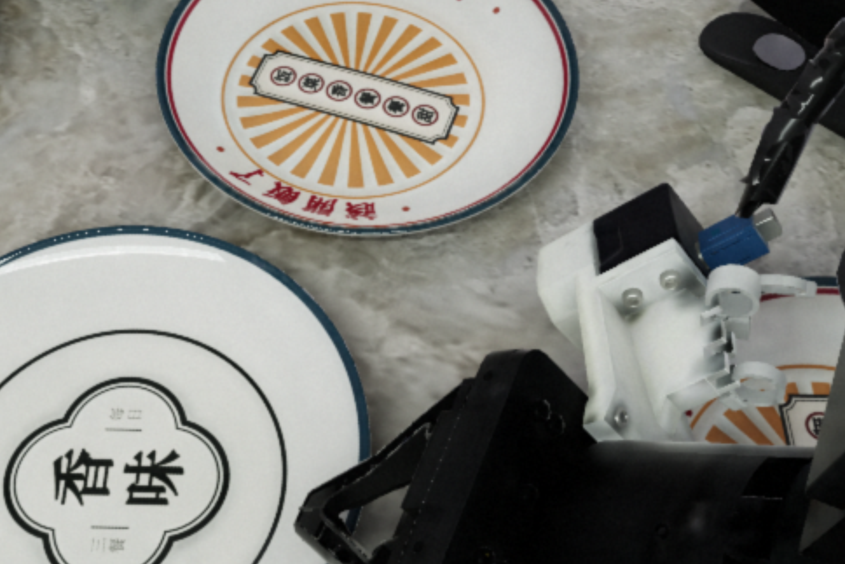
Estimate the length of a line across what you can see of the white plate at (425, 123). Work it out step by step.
Physical size ≈ 17.8 cm
Edges: (155, 83), (579, 83)
Size in pixels = 579 - 155 = 424 px
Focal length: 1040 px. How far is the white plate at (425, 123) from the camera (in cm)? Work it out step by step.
Distance = focal length × physical size / size in pixels = 1040 × 17.8 / 424 = 43.7 cm
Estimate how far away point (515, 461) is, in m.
0.236
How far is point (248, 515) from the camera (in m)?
0.353
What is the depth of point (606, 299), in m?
0.289
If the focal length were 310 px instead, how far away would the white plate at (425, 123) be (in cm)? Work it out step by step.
Distance = focal length × physical size / size in pixels = 310 × 17.8 / 424 = 13.0 cm
